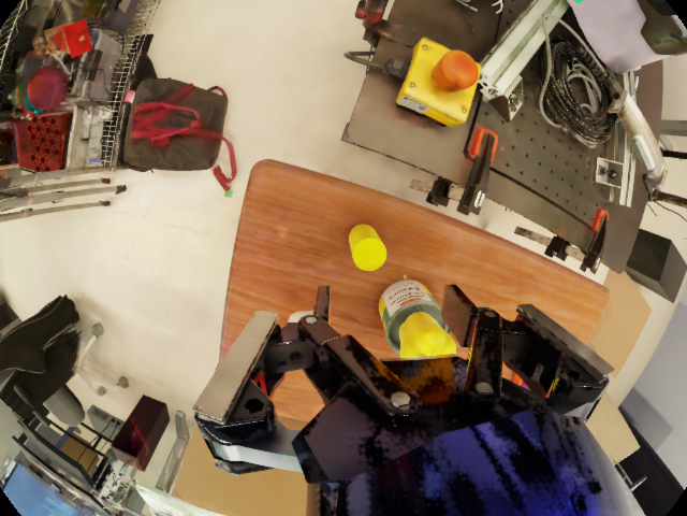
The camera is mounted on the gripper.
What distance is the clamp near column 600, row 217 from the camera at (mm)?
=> Somewhere near 322 mm.
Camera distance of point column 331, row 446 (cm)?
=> The camera is 6.0 cm from point column 331, row 446.
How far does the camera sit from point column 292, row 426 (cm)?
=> 40.0 cm.
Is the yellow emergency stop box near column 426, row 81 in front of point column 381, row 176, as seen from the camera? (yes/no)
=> yes
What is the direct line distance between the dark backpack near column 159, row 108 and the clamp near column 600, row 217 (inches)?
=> 45.5 in
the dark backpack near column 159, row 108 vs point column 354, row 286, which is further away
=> I'd go with the dark backpack near column 159, row 108.
